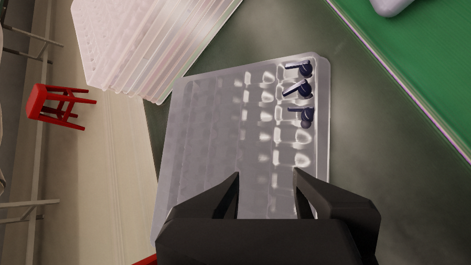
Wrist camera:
(1) Sideways adjustment for the stacked trays at pixel x=130, y=53?
Solution: left by 19.2 centimeters
(2) To center the dark blue earbud at pixel x=308, y=69 on the gripper's axis, what sideways and vertical motion is required?
Solution: right by 5.0 centimeters, up by 5.8 centimeters
(3) If the hand keeps moving straight where it points, how far until the fingertips are level with the stacked trays at pixel x=130, y=53?
Solution: approx. 21.3 centimeters
(4) if the hand moves 30 centimeters straight ahead, does it still fall short of the dark blue earbud at pixel x=308, y=69
Solution: no
(5) How far should the hand move laterally to line up with point x=445, y=21?
Solution: right by 16.6 centimeters
(6) in gripper-cam coordinates, is point x=445, y=21 an up move or a down move?
Solution: up
(7) How far forward of the tool tip is point x=445, y=21, along the tool axis?
Solution: approx. 8.6 centimeters
